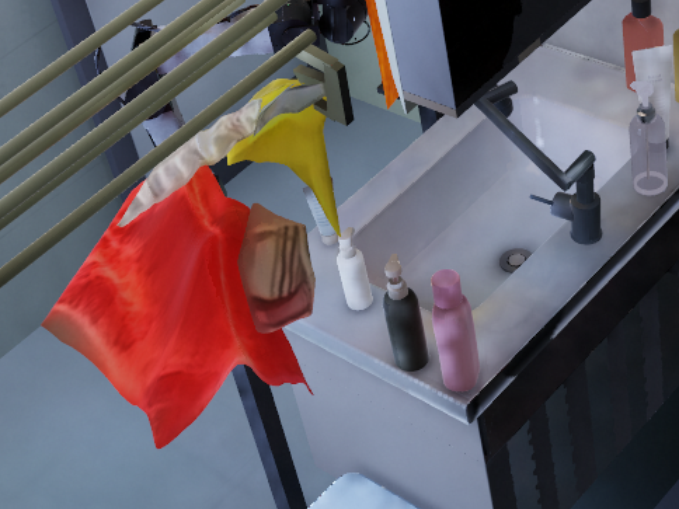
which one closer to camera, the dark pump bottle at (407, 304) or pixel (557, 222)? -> The dark pump bottle at (407, 304).
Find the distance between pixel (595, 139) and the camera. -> Roughly 2.65 m.
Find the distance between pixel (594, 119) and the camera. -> Roughly 2.64 m.
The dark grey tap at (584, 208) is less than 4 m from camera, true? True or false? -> True.
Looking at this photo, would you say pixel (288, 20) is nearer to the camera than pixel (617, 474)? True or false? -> True.
